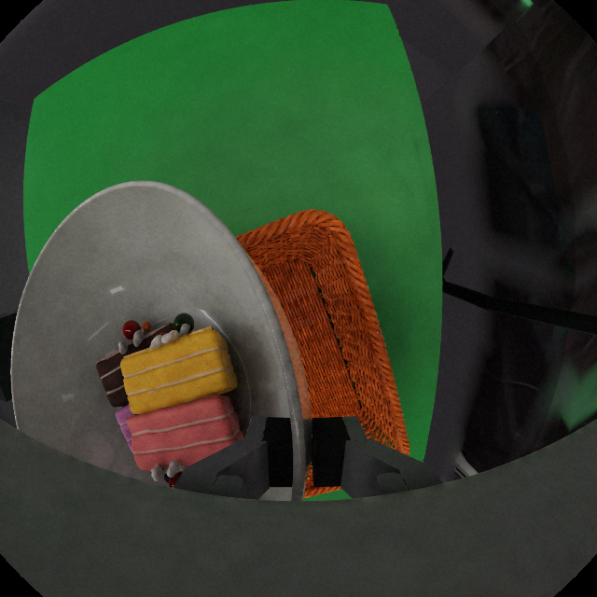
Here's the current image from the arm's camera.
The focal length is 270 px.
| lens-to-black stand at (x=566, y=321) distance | 23.7 cm |
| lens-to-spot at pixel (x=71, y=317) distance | 14.6 cm |
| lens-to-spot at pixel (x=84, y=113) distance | 24.4 cm |
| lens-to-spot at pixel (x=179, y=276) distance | 16.0 cm |
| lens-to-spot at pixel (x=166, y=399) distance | 12.4 cm |
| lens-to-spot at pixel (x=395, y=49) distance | 23.6 cm |
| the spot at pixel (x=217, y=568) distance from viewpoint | 2.0 cm |
